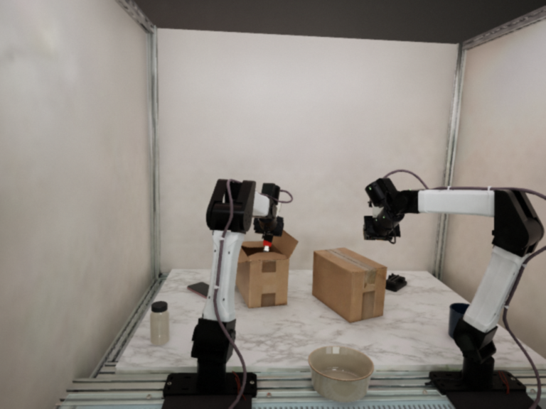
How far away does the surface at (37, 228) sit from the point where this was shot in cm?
70.2

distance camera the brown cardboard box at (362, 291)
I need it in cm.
117.7

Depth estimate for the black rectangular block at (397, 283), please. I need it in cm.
149.4

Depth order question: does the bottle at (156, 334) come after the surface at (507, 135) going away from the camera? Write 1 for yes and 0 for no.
0

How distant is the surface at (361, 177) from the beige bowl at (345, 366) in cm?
86.7

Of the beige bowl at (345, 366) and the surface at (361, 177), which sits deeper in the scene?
surface at (361, 177)

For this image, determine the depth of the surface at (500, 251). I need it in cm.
79.9

